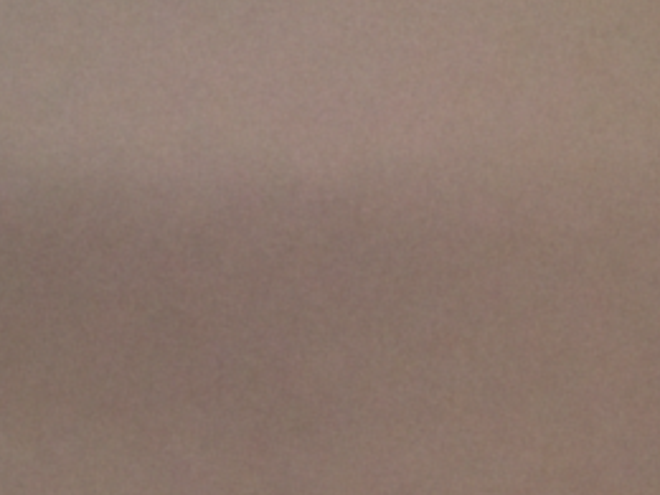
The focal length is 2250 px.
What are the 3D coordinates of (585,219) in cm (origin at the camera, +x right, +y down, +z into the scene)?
(3.4, -0.4, 29.6)

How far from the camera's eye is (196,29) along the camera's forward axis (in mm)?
298

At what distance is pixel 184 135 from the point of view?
299mm

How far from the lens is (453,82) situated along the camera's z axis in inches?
11.64

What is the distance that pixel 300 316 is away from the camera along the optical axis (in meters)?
0.299

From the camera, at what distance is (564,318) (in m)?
0.297

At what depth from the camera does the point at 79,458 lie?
30.3 cm

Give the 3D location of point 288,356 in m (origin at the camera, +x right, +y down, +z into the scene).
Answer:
(-0.006, 0.015, 0.300)

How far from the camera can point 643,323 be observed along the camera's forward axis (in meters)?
0.296

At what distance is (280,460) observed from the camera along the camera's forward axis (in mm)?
301

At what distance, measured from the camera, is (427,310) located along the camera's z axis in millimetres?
298
